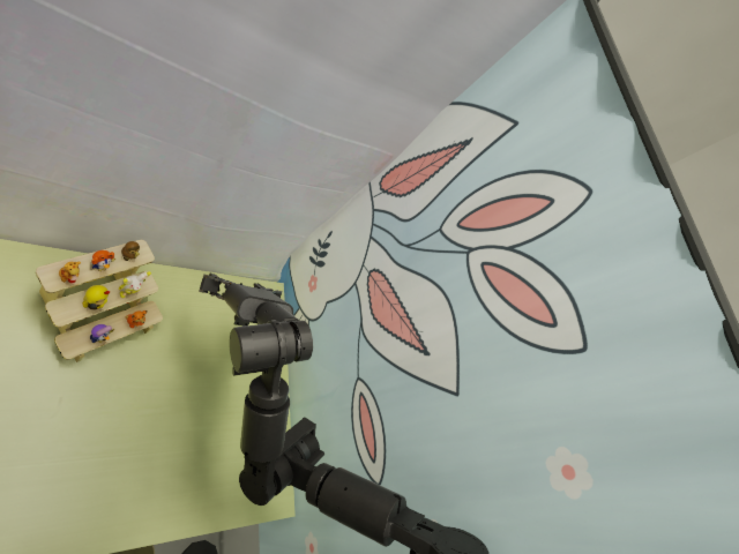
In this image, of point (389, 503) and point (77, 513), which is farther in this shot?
point (77, 513)

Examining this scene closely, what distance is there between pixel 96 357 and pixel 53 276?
211 millimetres

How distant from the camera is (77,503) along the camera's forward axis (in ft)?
2.770

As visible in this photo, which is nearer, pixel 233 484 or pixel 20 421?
pixel 20 421

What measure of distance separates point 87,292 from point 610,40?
3.140ft

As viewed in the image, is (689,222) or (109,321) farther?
(109,321)

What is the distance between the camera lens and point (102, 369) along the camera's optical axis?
3.107 feet

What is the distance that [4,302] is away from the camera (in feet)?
2.896

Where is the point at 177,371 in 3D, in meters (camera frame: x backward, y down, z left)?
(-1.041, 0.213, 0.436)

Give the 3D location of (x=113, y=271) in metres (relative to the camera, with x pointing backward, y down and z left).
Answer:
(-0.888, -0.010, 0.495)

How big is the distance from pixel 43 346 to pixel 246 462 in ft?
1.636

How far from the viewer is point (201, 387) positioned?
1.062 meters

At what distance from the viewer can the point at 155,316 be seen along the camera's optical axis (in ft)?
3.306

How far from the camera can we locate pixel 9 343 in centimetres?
86.6

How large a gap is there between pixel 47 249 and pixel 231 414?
0.531 meters

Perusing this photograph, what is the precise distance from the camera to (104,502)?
2.854 feet

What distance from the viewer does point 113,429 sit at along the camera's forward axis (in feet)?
3.025

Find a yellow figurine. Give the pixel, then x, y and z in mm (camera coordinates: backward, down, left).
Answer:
[92,296], at (-852, 35, 513)
